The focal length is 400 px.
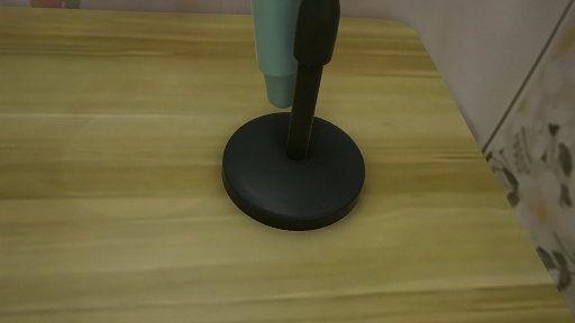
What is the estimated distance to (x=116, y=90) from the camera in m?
0.372

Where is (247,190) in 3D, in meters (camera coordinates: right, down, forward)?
(-0.029, 0.021, 0.289)

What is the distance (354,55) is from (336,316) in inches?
11.72

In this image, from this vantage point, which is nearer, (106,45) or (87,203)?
(87,203)

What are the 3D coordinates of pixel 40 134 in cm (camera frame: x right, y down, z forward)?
(-20.1, -2.2, 32.7)

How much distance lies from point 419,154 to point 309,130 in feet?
0.402

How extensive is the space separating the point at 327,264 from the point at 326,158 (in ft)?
0.269

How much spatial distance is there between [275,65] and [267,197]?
9.2 centimetres

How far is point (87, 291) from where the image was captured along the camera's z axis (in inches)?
9.68

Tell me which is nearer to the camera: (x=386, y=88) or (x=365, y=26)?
(x=386, y=88)

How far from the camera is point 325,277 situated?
26.7 centimetres

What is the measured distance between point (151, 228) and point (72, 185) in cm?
7.2

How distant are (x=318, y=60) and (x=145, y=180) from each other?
0.535ft

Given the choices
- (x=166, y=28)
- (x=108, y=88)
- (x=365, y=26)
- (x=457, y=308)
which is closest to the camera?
(x=457, y=308)

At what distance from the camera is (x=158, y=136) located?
1.110 feet

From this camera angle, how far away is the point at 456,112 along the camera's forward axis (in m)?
0.399

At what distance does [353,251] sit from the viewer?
28.2cm

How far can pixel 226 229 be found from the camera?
11.19 inches

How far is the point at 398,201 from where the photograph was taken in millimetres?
316

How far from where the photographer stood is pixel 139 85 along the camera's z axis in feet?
1.245

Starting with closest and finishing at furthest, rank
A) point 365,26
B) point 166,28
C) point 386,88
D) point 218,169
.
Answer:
1. point 218,169
2. point 386,88
3. point 166,28
4. point 365,26

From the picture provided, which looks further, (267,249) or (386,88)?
(386,88)

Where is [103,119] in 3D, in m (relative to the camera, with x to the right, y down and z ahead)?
(-0.158, -0.036, 0.345)
